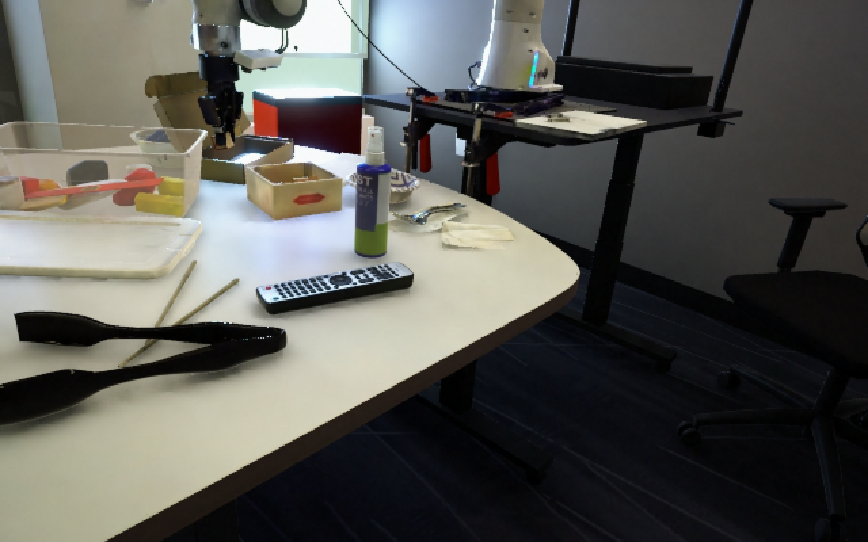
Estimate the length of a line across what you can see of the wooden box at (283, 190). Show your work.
Physical size ≈ 18.3 cm
Edge pixels: (246, 194), (342, 186)
Size in the image = √((342 - 246)² + (194 - 186)²) = 96 px
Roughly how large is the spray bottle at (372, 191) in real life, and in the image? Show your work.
Physical size ≈ 15.8 cm
Edge pixels: (369, 258), (375, 153)
Size in the image = √((375 - 369)² + (258 - 153)²) = 105 px
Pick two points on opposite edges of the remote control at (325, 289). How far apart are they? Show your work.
Physical size ≈ 20.6 cm
Edge pixels: (259, 302), (413, 273)
Size in the image = √((413 - 259)² + (302 - 273)²) = 157 px
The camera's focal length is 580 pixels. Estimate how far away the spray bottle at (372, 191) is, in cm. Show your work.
Depth = focal length · physical size / size in the image = 580 · 15.8 / 105 = 87.3 cm
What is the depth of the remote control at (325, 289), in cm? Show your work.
Depth = focal length · physical size / size in the image = 580 · 20.6 / 157 = 76.1 cm
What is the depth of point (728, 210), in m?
2.33
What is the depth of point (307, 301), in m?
0.71
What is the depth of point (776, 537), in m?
1.41
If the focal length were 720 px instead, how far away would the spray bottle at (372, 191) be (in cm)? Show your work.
Depth = focal length · physical size / size in the image = 720 · 15.8 / 105 = 108.3 cm
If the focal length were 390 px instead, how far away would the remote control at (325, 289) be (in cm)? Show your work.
Depth = focal length · physical size / size in the image = 390 · 20.6 / 157 = 51.2 cm
